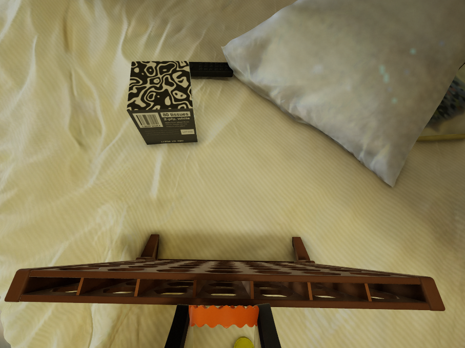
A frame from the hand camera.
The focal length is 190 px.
To grasp the patterned box at <153, 114>, what opening width is needed in mm? Just the number.
114
Along its longest axis, how long is the patterned box at <153, 114> in mm? Just the number.
166
I need the actual distance from the round game chip at <205, 316> to the patterned box at <153, 114>, not the on-screen one. (Unit: mm) Just the number.
326
